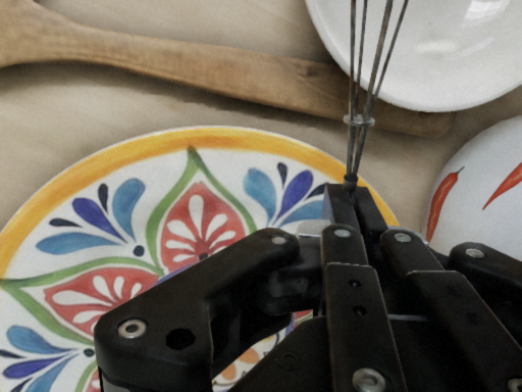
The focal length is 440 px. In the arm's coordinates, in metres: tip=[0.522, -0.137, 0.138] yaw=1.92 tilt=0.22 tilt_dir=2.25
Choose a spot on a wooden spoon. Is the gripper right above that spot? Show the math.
Wooden spoon: pixel (224, 68)
Spot straight below the gripper: (294, 157)
Offset right in the image ≈ -0.039 m
Offset up in the image ≈ 0.044 m
Image right, in the arm's axes = (cos(yaw), sin(yaw)) = (cos(1.92), sin(1.92)) = (-0.342, 0.940)
Image up, in the arm's axes = (-sin(yaw), cos(yaw)) = (-0.940, -0.342)
Move = offset right × image right + offset up × image up = -0.039 × (-0.342, 0.940) + 0.044 × (-0.940, -0.342) = (-0.028, -0.052) m
Target = tip + move = (0.522, -0.137) + (-0.028, -0.052) = (0.494, -0.189) m
Distance to move = √((-0.028)² + (-0.052)²) = 0.059 m
Lined up (within 0.02 m)? 0.059 ≥ 0.02, so no
